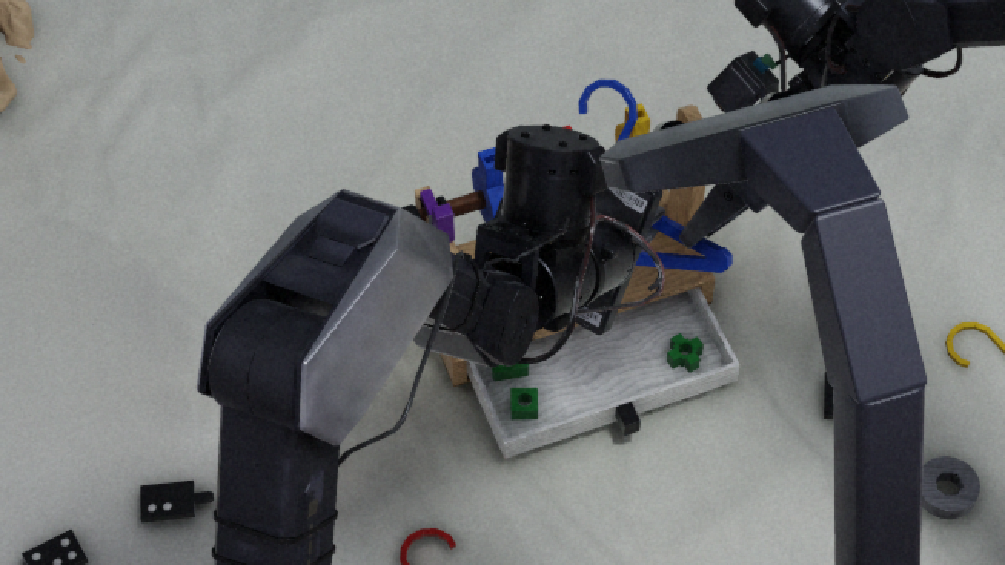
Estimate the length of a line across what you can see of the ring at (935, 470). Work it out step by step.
Physical size ≈ 5.2 cm
Edges: (951, 456), (951, 518)
Apparent size = 518 − 456 = 62 px
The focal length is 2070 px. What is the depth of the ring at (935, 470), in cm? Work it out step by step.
Depth = focal length × physical size / apparent size = 2070 × 5.2 / 62 = 173.6 cm
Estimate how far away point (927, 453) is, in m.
1.690
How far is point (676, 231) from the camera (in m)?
1.489
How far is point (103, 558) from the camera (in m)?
1.624
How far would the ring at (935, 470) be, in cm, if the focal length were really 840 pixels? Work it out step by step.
Depth = focal length × physical size / apparent size = 840 × 5.2 / 62 = 70.5 cm
